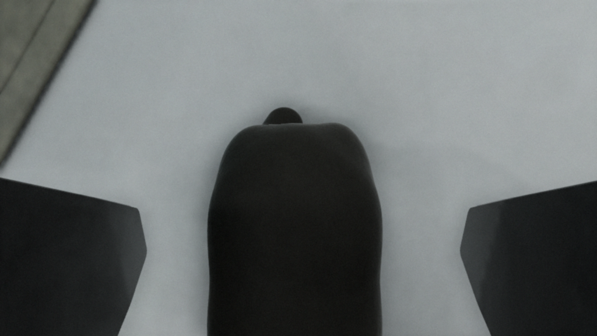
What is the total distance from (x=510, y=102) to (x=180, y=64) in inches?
3.24

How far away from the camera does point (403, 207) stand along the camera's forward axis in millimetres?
134

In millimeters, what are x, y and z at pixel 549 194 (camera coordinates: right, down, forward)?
(33, 4, 74)

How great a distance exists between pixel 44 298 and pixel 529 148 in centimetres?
11.3

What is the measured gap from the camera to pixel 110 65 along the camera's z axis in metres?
0.137

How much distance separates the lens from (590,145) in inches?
5.36

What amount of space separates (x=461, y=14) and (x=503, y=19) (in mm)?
11

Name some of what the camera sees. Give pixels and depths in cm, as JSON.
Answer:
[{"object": "dark toy animal", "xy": [278, 195], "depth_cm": 9.3}]

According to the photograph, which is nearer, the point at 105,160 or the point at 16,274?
the point at 16,274

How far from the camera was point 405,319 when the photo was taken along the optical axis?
0.432 ft

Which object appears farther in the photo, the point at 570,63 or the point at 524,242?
the point at 570,63

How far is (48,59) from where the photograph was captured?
0.438ft

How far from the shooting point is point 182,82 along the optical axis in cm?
13.7

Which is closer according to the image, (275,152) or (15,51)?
(275,152)

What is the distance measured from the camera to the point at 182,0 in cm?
13.9

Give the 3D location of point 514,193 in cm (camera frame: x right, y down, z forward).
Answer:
(5.3, 0.6, 13.5)

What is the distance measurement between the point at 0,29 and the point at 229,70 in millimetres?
56

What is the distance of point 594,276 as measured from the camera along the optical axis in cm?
6.4
